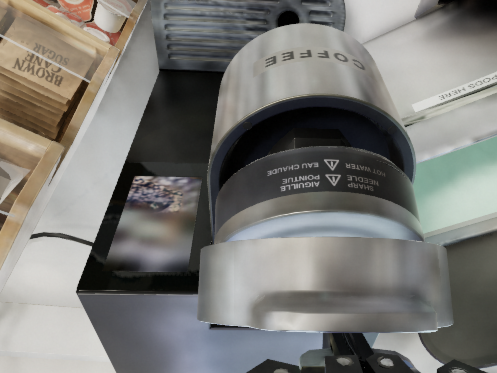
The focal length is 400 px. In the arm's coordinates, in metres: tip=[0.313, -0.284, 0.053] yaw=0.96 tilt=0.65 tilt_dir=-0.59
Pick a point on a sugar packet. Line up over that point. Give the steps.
Sugar packet: pixel (46, 99)
Going straight down, the gripper lands at: (322, 252)
Gap right in the image ≈ -0.197 m
Gap up in the image ≈ -0.018 m (measured in the arm's xy plane; from this camera angle, the point appears above the landing spot)
Image right, in the arm's axes = (cos(yaw), sin(yaw)) = (cos(0.96), sin(0.96)) = (0.574, 0.819)
Image up, in the arm's axes = (-sin(yaw), cos(yaw)) = (-0.819, 0.574)
Move = gap right × image right + gap up × image up = -0.197 × (0.574, 0.819) + (-0.018) × (-0.819, 0.574) = (-0.098, -0.172) m
Goal = tip + move = (0.313, -0.284) + (-0.098, -0.172) = (0.215, -0.456) m
Distance to move = √((-0.098)² + (-0.172)²) = 0.198 m
Lined up to begin with (within 0.02 m)? 0.198 ≥ 0.02, so no
